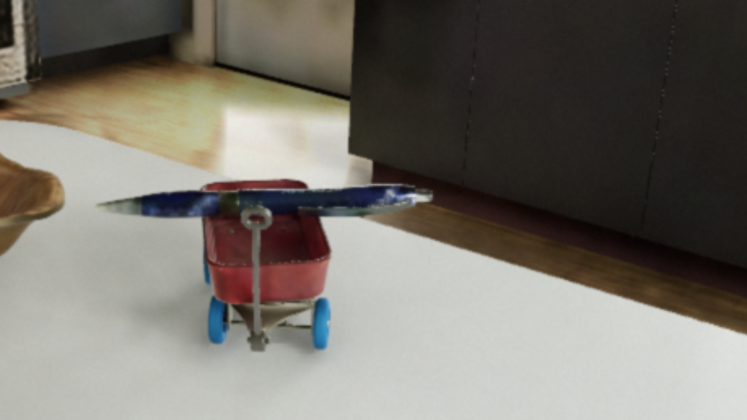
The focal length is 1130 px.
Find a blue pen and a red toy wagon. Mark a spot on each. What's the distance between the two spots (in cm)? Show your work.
Blue pen: pixel (340, 204), depth ≈ 48.4 cm
Red toy wagon: pixel (272, 259), depth ≈ 48.3 cm
Gap in the image plane ≈ 3.7 cm
Depth gap = 48.4 - 48.3 = 0.1 cm
Straight-line distance = sqrt(gap in the image plane^2 + depth gap^2) = sqrt(3.7^2 + 0.1^2) = 3.7 cm
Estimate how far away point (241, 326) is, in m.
0.482
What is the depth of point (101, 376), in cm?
43.8
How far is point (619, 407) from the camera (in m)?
0.434
